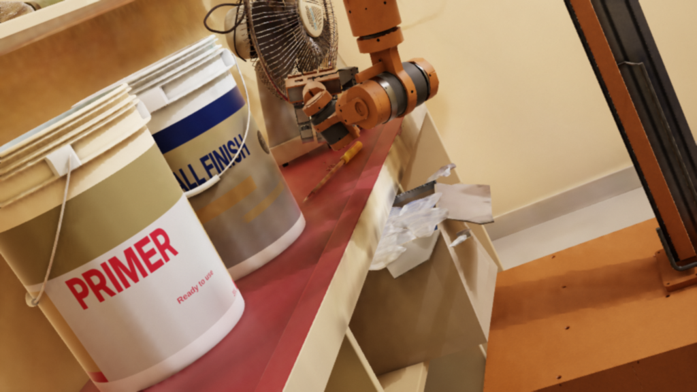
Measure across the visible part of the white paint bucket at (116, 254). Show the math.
Real span ≈ 41.1 cm
Edges: (44, 122), (171, 375)
Span in pixels = √((171 - 44)² + (375 - 122)²) = 283 px
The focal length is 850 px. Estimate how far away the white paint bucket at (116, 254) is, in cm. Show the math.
Distance from the camera = focal length × real span / span in pixels = 850 × 41.1 / 283 = 123.4 cm
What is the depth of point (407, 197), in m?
1.735
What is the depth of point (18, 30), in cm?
125.3
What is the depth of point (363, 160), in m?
1.887
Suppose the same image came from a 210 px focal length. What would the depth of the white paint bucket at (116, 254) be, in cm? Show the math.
Distance from the camera = focal length × real span / span in pixels = 210 × 41.1 / 283 = 30.5 cm
